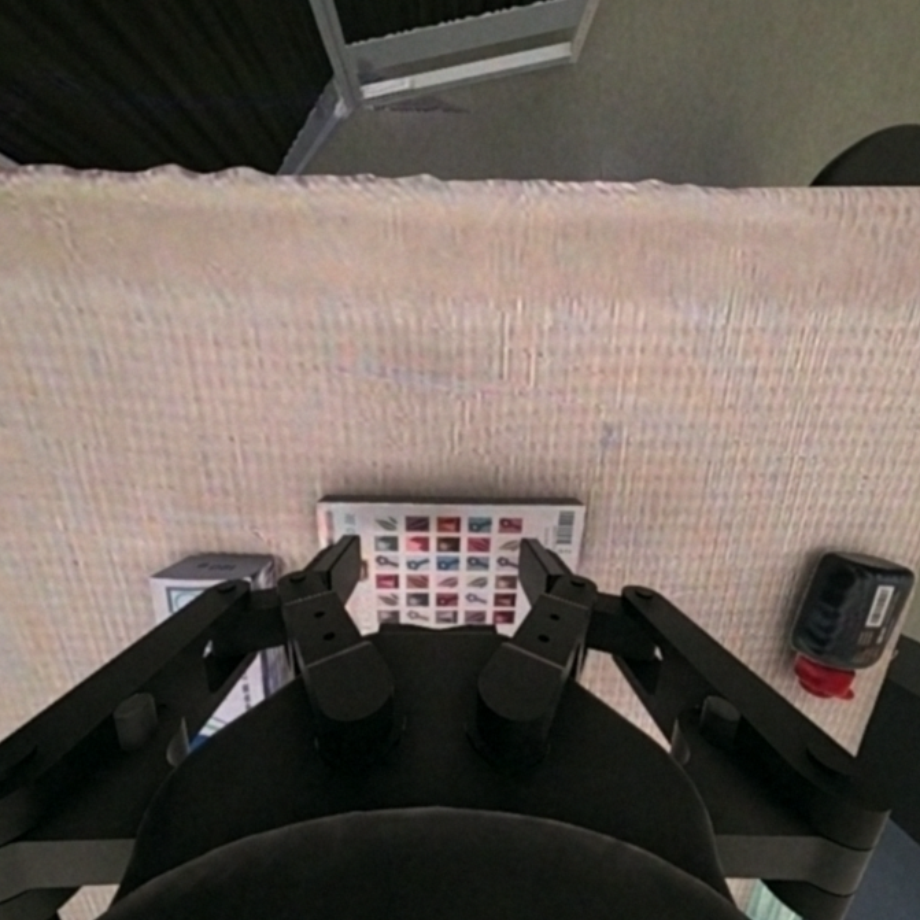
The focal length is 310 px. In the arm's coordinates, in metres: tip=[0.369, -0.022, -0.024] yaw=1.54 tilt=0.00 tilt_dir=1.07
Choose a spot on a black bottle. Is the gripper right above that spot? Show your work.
Black bottle: pixel (845, 598)
Where the gripper would land: (441, 521)
Error right in the image ≈ 0.267 m
Error up in the image ≈ -0.045 m
Image right, in the arm's axes = (cos(yaw), sin(yaw)) = (cos(1.54), sin(1.54)) = (0.031, 1.000)
Image up, in the arm's axes = (-sin(yaw), cos(yaw)) = (-1.000, 0.031)
Move = error right · image right + error up · image up = 0.267 · (0.031, 1.000) + (-0.045) · (-1.000, 0.031) = (0.053, 0.266) m
New position = tip + move = (0.369, -0.022) + (0.053, 0.266) = (0.422, 0.244) m
Distance to move = √(0.053² + 0.266²) = 0.271 m
Lined up (within 0.02 m)? 0.271 ≥ 0.02, so no
